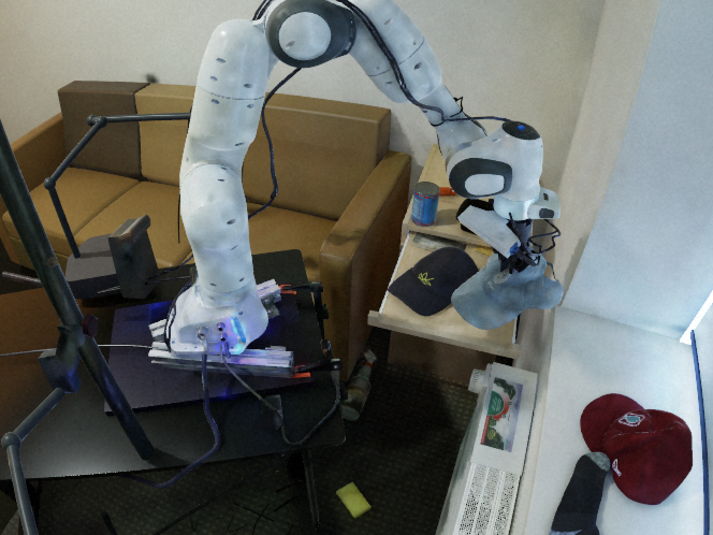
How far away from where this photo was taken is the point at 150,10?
6.144 ft

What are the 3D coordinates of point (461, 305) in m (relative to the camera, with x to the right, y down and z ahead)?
(0.231, 0.083, 1.079)

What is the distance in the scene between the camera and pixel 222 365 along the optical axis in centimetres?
99.9

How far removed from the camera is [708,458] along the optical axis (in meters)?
0.78

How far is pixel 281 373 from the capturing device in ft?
3.30

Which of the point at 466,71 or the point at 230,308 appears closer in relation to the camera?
the point at 230,308

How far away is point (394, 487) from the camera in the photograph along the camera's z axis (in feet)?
5.21

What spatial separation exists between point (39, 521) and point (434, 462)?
4.821ft

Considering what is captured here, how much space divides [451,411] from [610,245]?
103.0cm

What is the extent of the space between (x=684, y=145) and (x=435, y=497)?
1.32m

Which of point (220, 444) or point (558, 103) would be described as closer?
point (220, 444)

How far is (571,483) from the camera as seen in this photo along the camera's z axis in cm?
80.1

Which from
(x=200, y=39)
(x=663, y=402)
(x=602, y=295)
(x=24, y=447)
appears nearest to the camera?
(x=24, y=447)

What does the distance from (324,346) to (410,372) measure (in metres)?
0.97

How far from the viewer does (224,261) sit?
0.87 m

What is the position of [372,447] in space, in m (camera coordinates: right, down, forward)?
(0.057, 0.645, 1.707)

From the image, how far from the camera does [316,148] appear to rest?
6.140ft
